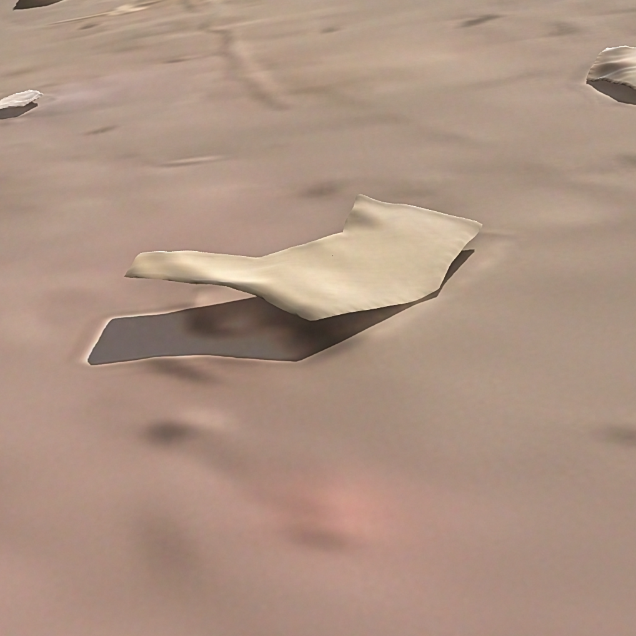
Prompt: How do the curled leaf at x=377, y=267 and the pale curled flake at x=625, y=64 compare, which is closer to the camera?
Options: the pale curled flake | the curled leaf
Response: the curled leaf

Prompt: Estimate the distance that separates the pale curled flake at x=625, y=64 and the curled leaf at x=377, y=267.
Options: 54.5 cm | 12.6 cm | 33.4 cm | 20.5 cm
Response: 20.5 cm

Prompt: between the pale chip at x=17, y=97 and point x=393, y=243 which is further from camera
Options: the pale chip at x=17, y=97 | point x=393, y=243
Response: the pale chip at x=17, y=97

